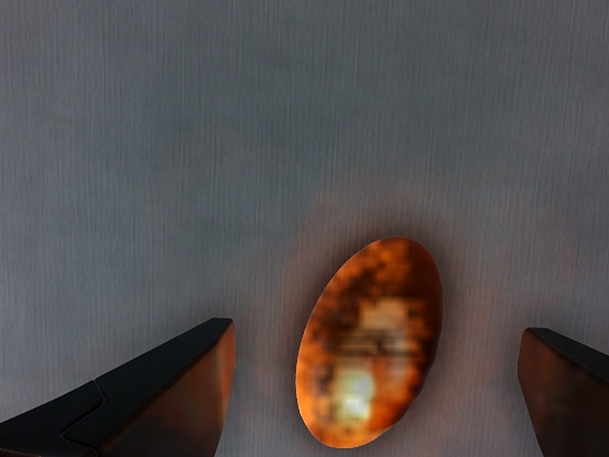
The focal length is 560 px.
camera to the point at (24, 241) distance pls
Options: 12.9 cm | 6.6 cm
12.9 cm

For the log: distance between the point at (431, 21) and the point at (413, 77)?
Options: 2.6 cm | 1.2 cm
1.2 cm

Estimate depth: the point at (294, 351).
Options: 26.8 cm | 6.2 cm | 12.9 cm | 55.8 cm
12.9 cm

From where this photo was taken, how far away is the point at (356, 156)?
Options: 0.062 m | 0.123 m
0.123 m

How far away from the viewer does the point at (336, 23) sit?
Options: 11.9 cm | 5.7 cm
11.9 cm

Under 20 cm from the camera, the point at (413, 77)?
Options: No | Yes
Yes

